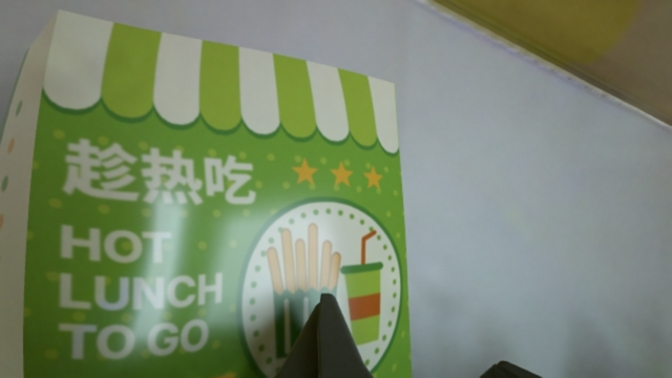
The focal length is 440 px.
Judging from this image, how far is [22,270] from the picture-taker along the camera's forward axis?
9.4 centimetres

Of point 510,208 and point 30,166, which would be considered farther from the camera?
point 510,208

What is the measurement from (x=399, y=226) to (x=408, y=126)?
0.361 ft

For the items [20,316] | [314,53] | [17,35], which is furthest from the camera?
[314,53]

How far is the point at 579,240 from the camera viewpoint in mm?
302

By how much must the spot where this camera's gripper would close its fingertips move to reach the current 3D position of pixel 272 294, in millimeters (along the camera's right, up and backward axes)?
(-14, 5, -4)

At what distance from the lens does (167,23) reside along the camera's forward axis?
0.185 metres

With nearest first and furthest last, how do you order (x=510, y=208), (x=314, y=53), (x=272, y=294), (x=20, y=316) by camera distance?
(x=20, y=316)
(x=272, y=294)
(x=314, y=53)
(x=510, y=208)

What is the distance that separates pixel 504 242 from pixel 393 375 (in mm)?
160

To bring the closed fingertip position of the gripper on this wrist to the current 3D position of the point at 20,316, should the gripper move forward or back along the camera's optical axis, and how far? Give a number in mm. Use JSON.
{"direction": "back", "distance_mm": 18}

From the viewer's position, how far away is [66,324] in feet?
0.306

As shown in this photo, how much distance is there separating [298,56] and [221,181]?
12.0 centimetres

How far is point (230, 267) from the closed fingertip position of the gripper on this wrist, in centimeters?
2.7

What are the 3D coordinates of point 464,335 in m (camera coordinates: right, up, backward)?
(0.070, -0.080, -0.239)

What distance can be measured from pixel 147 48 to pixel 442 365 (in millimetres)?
202

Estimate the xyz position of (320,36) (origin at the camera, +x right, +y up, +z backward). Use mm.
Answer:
(-8, 77, -222)

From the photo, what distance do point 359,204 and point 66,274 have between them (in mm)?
77

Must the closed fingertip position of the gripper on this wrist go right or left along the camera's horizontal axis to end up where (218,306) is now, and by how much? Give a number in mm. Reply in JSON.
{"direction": "left", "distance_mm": 26}

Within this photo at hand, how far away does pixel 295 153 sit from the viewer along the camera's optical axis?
0.411 ft

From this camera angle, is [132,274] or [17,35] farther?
[17,35]

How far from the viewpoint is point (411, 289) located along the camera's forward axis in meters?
0.226

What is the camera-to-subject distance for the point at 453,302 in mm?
238

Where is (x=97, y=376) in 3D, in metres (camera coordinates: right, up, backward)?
(-0.051, -0.040, -0.094)

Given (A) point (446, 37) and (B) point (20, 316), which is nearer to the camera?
(B) point (20, 316)

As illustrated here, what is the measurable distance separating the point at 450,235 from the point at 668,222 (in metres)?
0.245

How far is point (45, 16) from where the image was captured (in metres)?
0.163

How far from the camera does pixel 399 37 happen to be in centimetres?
24.9
